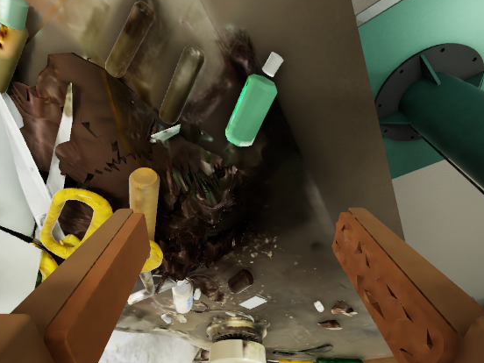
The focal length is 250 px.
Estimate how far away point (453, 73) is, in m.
0.614
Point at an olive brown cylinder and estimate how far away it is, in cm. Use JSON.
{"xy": [123, 53], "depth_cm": 16.4}
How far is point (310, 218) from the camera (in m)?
0.280
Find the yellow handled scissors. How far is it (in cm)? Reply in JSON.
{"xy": [21, 155], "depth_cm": 18.3}
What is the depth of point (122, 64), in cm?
16.9
